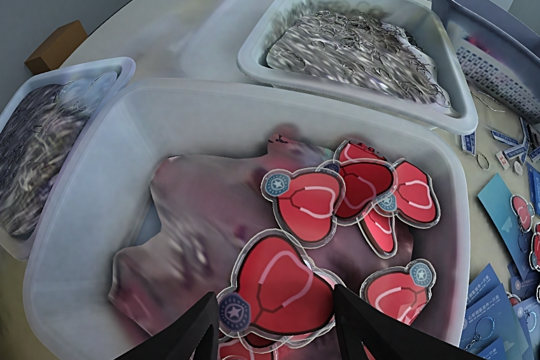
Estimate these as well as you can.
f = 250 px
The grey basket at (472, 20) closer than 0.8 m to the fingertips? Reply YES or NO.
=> YES.
